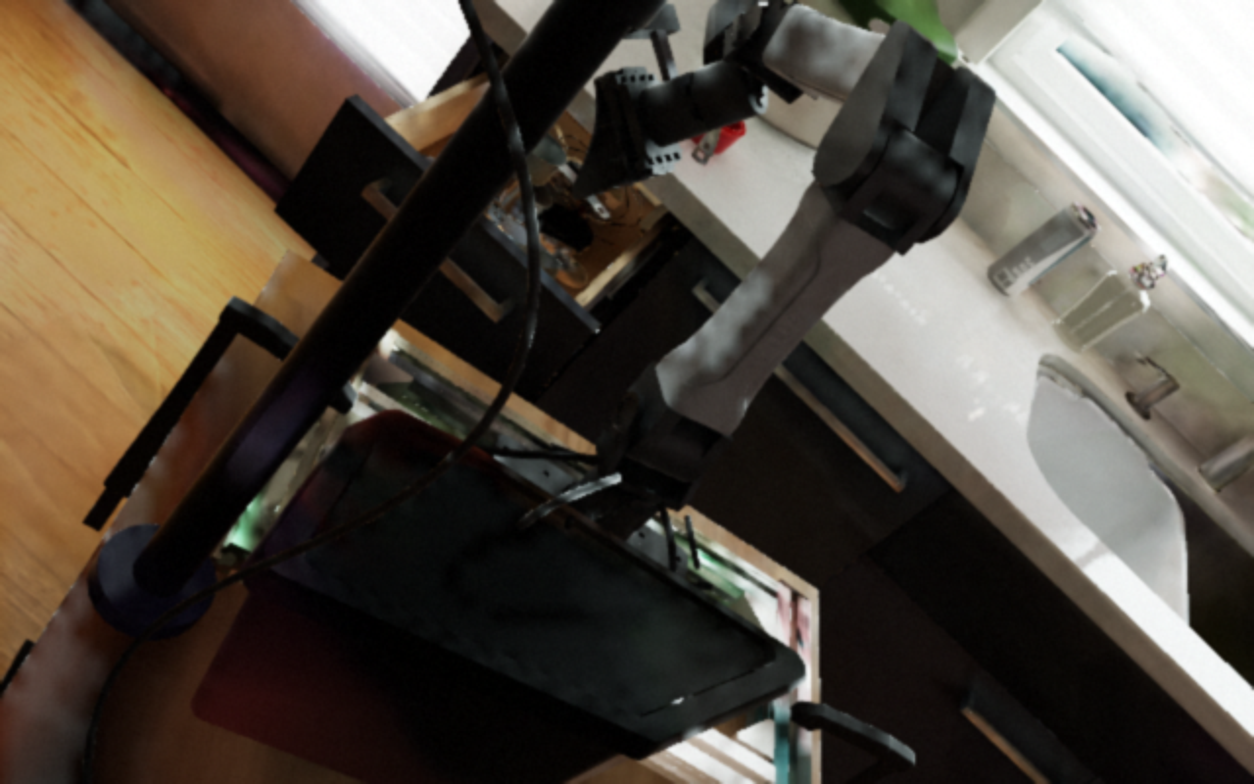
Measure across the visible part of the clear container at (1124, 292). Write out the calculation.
True span ~ 18.8 cm
Edge pixels: (1058, 336), (1171, 262)
Span in the image = sqrt((1171 - 1058)**2 + (336 - 262)**2) = 135 px
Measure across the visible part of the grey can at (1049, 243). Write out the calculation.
True span ~ 16.3 cm
Edge pixels: (994, 286), (1091, 213)
Span in the image = sqrt((1091 - 994)**2 + (286 - 213)**2) = 121 px
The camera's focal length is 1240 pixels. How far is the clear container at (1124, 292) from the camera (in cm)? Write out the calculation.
Distance from the camera = focal length * true span / span in the image = 1240 * 18.8 / 135 = 172.7 cm
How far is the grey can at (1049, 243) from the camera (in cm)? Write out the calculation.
Distance from the camera = focal length * true span / span in the image = 1240 * 16.3 / 121 = 167.0 cm
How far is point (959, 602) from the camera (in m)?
1.49
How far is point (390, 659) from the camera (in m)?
0.69
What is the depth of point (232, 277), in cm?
218.0
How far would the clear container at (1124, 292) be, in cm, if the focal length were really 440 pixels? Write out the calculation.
Distance from the camera = focal length * true span / span in the image = 440 * 18.8 / 135 = 61.3 cm
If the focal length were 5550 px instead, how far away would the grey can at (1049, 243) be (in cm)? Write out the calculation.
Distance from the camera = focal length * true span / span in the image = 5550 * 16.3 / 121 = 747.6 cm
